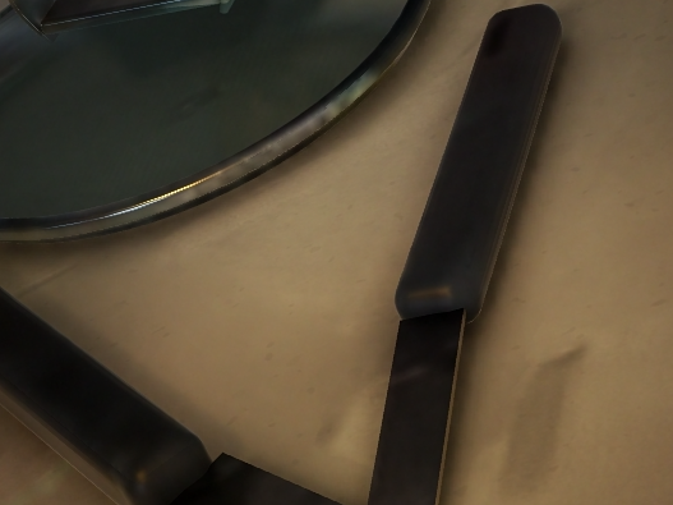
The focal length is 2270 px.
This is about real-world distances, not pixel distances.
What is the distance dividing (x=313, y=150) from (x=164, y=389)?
0.097 metres

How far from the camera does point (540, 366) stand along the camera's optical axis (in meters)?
0.512

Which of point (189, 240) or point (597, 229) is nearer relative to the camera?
point (597, 229)

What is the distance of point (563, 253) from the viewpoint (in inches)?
21.39

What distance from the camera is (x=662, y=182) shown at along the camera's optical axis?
55.2cm

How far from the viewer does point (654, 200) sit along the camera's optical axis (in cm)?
54.7

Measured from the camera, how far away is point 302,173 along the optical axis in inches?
24.34

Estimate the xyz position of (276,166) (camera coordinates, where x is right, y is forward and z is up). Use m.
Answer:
(-0.017, 0.626, 0.024)

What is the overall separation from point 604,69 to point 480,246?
0.291 ft

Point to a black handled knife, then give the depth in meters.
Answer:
[420, 379], 0.513 meters

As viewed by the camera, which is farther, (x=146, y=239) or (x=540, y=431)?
(x=146, y=239)

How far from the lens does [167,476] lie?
1.646ft

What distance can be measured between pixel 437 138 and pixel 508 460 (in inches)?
5.47

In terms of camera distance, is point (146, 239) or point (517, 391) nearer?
point (517, 391)

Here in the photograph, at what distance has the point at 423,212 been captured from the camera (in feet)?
1.823

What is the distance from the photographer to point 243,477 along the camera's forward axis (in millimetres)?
502

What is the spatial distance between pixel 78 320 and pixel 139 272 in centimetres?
2.1

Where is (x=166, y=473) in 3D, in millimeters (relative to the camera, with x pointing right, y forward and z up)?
(-37, 501, -49)
